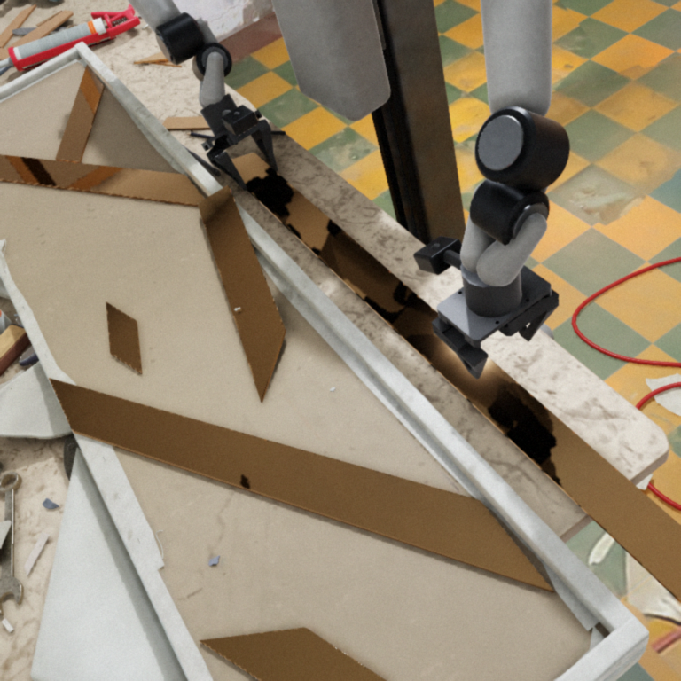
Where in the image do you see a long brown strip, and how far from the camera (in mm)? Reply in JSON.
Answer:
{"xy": [661, 557], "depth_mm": 733}

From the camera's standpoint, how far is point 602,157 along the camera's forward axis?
2331mm

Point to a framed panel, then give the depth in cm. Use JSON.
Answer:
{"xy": [497, 626], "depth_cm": 67.1}

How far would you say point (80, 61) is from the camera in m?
1.546

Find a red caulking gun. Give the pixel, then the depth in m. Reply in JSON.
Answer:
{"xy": [92, 31], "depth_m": 1.699}

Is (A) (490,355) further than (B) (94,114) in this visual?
No

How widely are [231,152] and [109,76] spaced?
0.321 m

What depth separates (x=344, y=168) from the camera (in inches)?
102.45

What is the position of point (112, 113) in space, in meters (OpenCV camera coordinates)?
(-0.430, -0.428, 1.390)

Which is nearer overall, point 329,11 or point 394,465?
point 394,465

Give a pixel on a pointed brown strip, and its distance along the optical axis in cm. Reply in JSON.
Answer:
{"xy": [262, 343], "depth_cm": 93.2}

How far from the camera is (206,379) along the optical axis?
0.934m

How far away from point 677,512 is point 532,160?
1.258 metres

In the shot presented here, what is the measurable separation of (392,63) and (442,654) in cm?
95.3

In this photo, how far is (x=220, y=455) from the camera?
85.2 cm

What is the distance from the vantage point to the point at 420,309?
1.000m

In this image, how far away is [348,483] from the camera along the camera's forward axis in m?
0.789

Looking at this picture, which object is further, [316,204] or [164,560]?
[316,204]

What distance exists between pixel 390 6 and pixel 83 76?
0.679 meters

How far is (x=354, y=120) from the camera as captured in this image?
1222 mm

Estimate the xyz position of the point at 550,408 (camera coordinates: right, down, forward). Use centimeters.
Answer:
(24.7, 8.0, 87.0)
